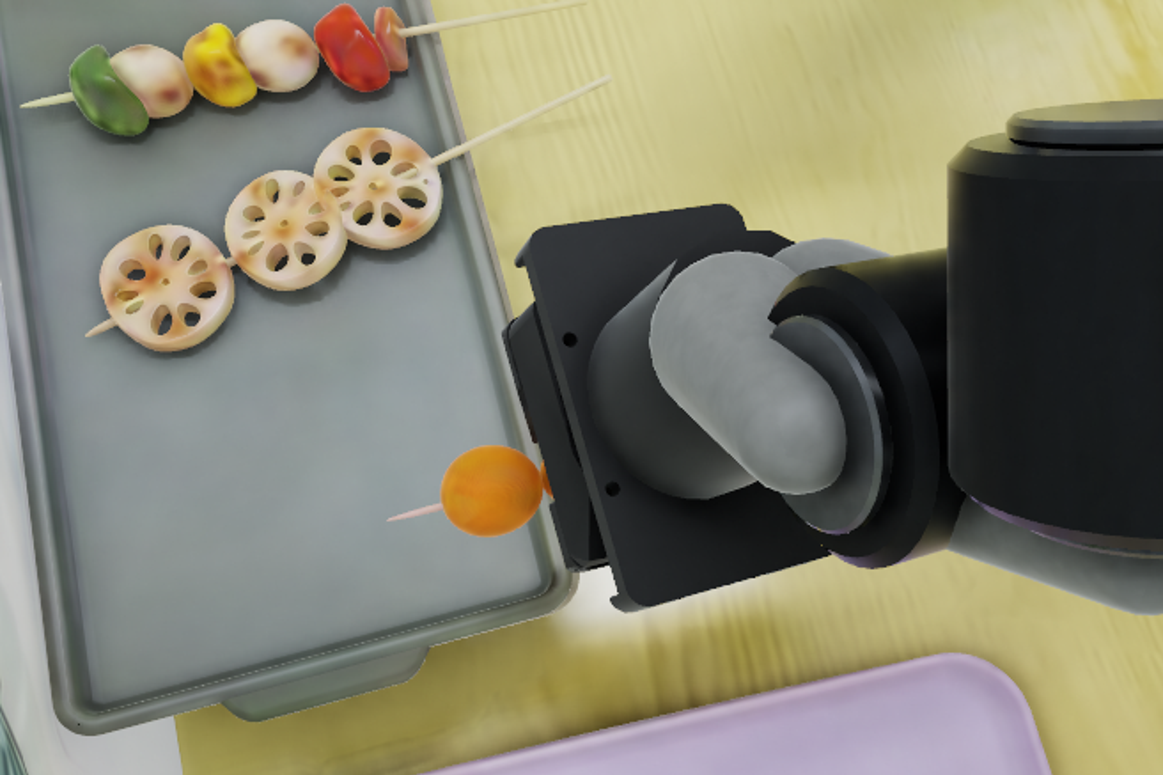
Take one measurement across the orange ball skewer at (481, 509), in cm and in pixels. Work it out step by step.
Actual span ≈ 2.7 cm
Opposite edges: (446, 471), (503, 534)
Span in the image = √((503 − 446)² + (534 − 471)²) = 85 px
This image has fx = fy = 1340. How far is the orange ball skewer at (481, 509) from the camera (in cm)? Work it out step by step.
Distance from the camera = focal length × actual span / span in the image = 1340 × 2.7 / 85 = 42.6 cm
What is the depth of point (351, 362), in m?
0.552
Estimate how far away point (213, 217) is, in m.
0.572
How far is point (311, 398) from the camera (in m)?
0.545
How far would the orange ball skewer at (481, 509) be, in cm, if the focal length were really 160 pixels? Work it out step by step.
Distance from the camera = focal length × actual span / span in the image = 160 × 2.7 / 85 = 5.1 cm
